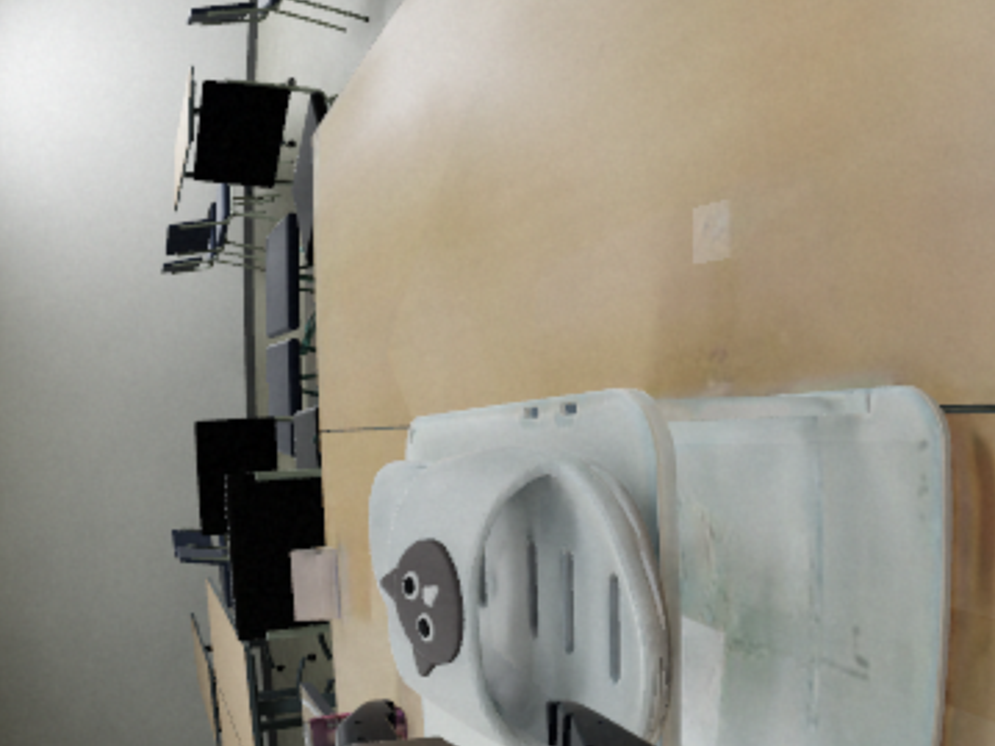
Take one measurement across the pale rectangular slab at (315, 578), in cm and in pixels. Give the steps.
Actual span ≈ 12.1 cm
Edges: (313, 549), (318, 620)
Span in the image = √((318 - 313)² + (620 - 549)²) = 71 px
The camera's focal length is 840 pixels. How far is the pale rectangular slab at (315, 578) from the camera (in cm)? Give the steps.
Depth = focal length × actual span / span in the image = 840 × 12.1 / 71 = 143.2 cm
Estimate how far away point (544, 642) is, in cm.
29.8
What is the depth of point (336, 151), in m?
1.25
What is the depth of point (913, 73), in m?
0.31
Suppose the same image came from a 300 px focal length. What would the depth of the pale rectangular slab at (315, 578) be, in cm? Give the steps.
Depth = focal length × actual span / span in the image = 300 × 12.1 / 71 = 51.1 cm
